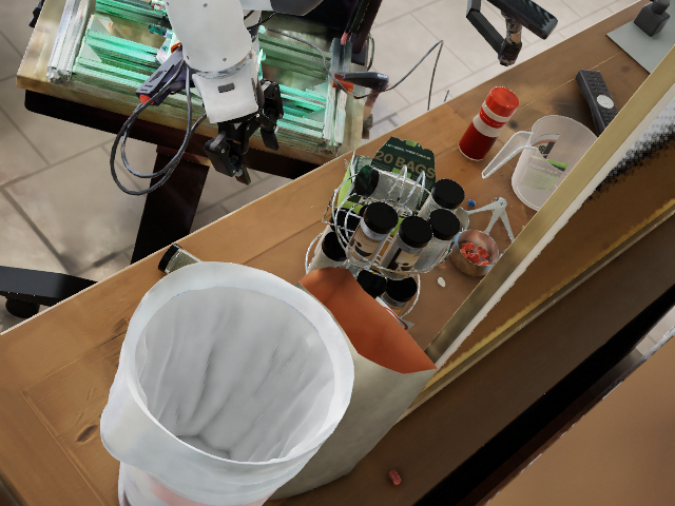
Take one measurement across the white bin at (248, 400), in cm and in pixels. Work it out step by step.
Physical size ≈ 24.6 cm
Edges: (113, 383), (353, 383)
Apparent size = 353 - 113 = 240 px
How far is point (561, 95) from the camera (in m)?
2.035
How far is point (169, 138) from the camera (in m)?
1.909
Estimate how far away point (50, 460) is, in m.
1.311
